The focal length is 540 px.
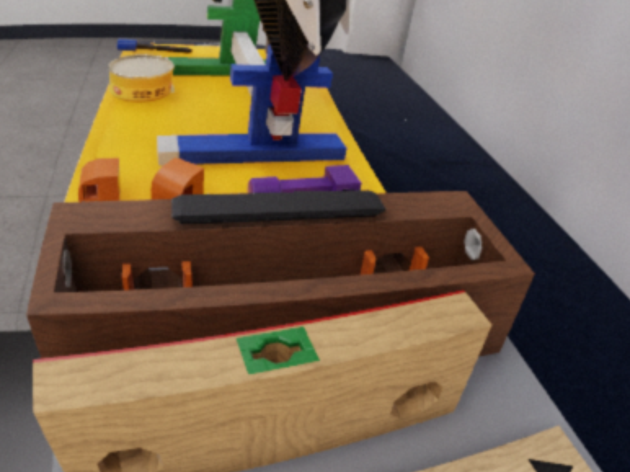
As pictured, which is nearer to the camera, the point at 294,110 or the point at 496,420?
the point at 496,420

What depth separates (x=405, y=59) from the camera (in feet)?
3.943

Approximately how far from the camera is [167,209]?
0.294 metres

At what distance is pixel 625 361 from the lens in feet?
1.593

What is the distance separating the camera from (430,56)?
109.2 centimetres

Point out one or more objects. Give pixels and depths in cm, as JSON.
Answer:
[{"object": "round can", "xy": [144, 75], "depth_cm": 54.7}]

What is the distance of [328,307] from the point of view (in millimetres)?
257

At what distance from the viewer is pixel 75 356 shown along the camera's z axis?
0.200 meters

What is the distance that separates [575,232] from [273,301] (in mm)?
625

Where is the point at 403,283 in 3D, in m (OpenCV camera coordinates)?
(0.044, 0.024, 0.267)

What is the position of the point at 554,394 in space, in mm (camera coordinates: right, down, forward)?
(213, 150, 447)

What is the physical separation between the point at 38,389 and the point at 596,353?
503mm

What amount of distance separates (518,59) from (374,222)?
0.652 m

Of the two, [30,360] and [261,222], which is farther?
[30,360]

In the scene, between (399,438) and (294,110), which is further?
(294,110)

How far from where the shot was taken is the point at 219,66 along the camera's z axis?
0.638m

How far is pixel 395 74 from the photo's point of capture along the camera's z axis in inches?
44.28

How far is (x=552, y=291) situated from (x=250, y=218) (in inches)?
16.63
